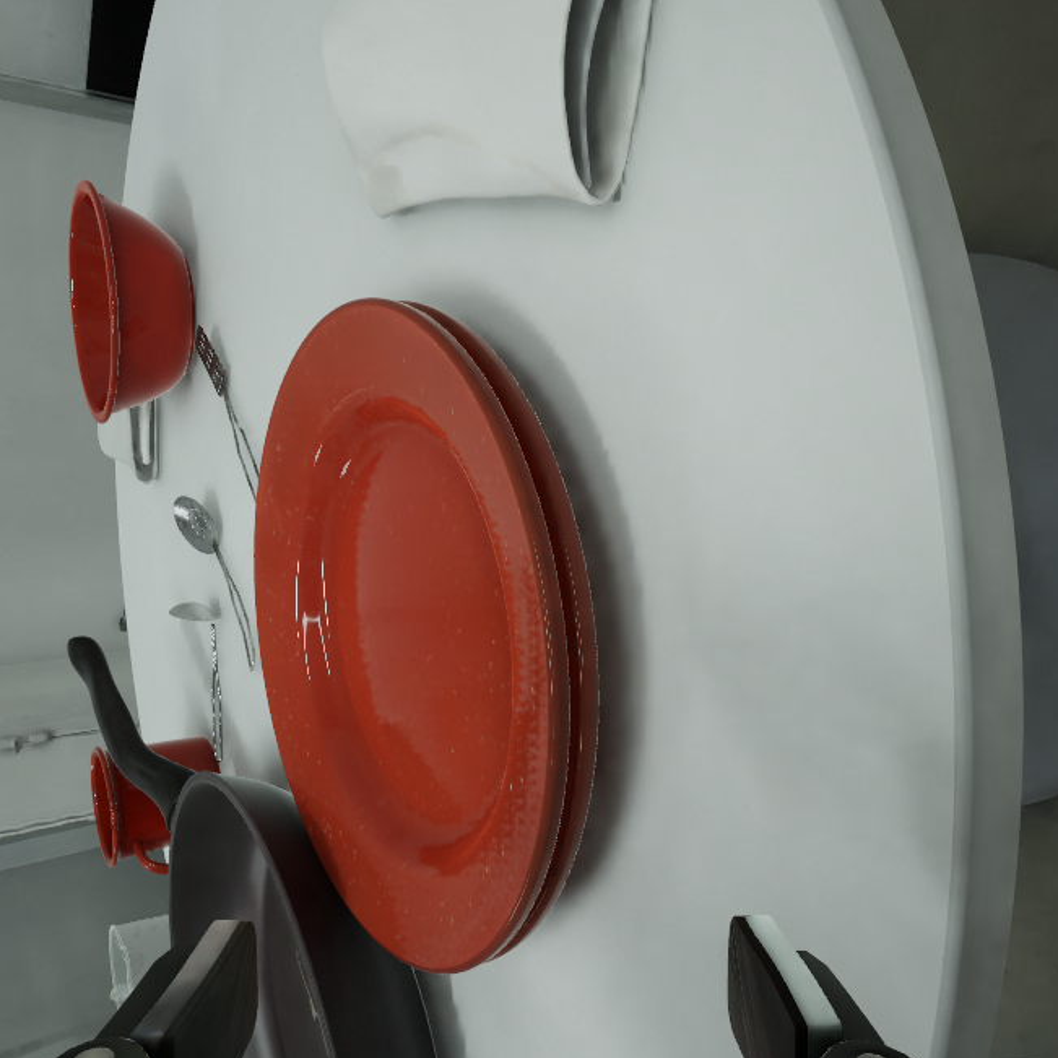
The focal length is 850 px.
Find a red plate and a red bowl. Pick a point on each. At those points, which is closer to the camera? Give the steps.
Red plate: at (450, 641), depth: about 32.1 cm
Red bowl: at (156, 340), depth: about 58.5 cm
Comparison: 32.1 < 58.5
Answer: red plate
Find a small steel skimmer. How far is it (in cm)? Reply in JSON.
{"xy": [184, 502], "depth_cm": 61.0}
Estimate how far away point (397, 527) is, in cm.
34.9
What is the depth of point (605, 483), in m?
0.263
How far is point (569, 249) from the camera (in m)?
0.267
